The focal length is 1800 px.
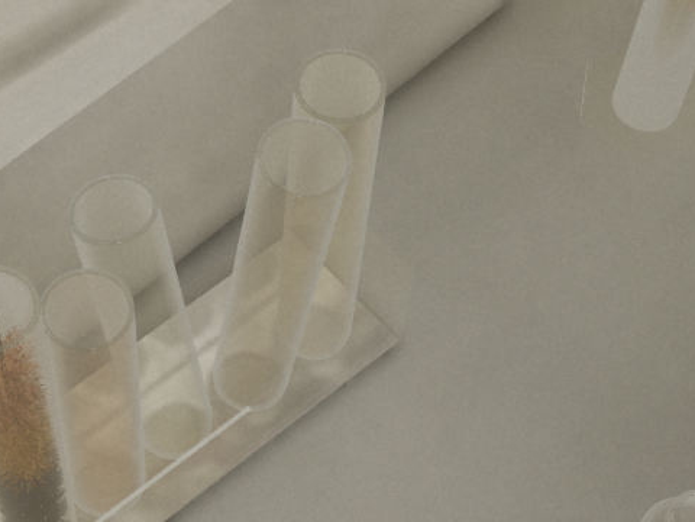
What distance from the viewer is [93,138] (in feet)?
2.09

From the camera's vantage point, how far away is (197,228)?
755 millimetres

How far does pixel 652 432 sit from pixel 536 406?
0.05 metres

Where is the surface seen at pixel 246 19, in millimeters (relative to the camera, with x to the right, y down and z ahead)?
(-37, -89, 663)

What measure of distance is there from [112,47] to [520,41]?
264 mm

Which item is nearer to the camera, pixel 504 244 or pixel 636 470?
pixel 636 470

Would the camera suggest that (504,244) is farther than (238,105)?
Yes

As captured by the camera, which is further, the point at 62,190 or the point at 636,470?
the point at 636,470

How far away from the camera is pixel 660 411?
743mm

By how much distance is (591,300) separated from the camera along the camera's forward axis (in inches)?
30.21

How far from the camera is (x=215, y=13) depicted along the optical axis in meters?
0.64

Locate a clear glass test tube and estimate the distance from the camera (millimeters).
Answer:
[297,195], 567 millimeters

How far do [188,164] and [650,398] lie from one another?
0.21m

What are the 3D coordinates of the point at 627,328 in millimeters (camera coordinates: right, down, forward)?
(118, 28, 762)

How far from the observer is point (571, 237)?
783mm

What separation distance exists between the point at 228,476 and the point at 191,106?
0.489 feet

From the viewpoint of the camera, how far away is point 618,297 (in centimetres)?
76.9

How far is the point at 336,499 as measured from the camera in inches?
28.06
